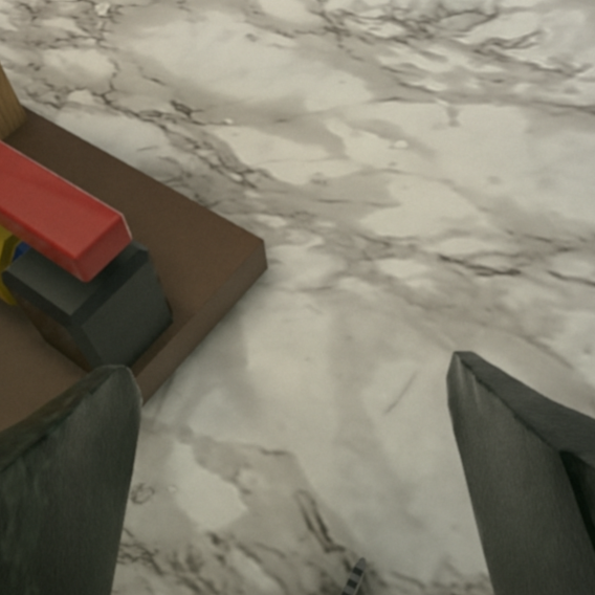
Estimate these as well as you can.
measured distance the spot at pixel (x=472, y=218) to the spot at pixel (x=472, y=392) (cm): 15
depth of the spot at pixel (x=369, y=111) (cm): 31
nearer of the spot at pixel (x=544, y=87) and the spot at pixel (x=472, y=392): spot at pixel (x=472, y=392)
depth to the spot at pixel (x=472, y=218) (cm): 27
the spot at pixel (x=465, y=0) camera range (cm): 35
